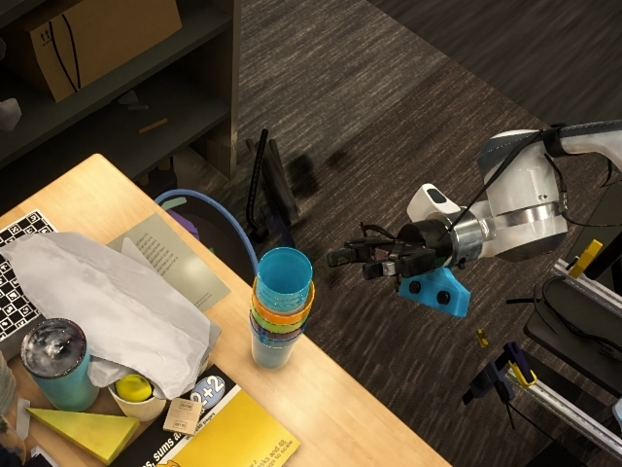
[INFO] 3D distance between the light blue tumbler at (67, 382) and the white crumpled sheet at (102, 307) (centimetres): 13.5
[INFO] the white cup at (149, 411) camera distance (centimetres): 104.1
[INFO] camera depth of the white crumpled sheet at (102, 307) (centimetres): 106.2
[INFO] the toy lemon at (129, 384) depth (from camera) (centimetres): 98.8
